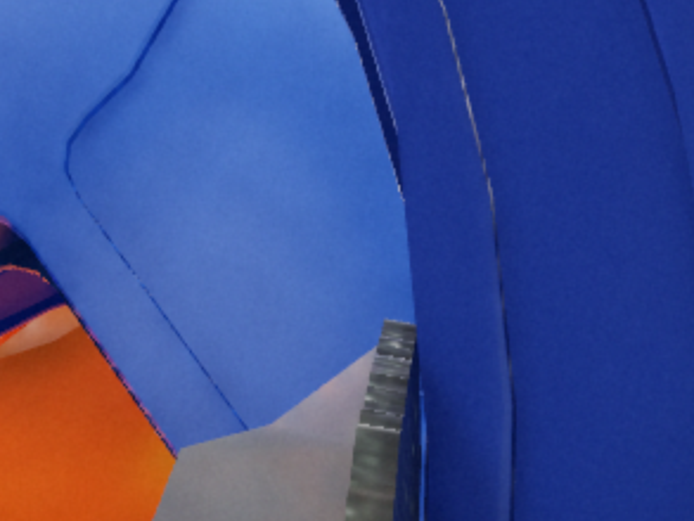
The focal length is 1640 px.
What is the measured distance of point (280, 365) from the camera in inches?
7.49

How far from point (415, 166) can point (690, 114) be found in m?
0.02

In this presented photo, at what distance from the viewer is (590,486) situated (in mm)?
119

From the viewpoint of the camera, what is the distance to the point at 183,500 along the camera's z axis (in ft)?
0.31

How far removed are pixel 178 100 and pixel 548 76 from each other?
3.20 inches

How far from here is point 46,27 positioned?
21.0 cm

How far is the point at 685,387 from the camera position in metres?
0.12

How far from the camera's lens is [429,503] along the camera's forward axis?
11.9 cm

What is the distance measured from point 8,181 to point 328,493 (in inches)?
4.57

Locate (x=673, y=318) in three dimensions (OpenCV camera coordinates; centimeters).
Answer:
(2.5, 0.4, 12.4)

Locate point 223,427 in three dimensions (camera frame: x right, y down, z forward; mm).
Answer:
(-14, 19, 186)

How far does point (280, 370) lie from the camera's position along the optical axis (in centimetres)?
19.0

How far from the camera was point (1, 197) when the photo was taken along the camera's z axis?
0.658 feet

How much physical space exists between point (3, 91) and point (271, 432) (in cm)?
11.3

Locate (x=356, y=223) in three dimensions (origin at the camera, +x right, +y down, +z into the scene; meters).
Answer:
(0.001, -0.004, 0.197)

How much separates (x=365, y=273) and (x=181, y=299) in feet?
0.07

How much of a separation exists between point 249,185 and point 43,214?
0.081ft

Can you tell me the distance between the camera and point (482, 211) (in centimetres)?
12.8
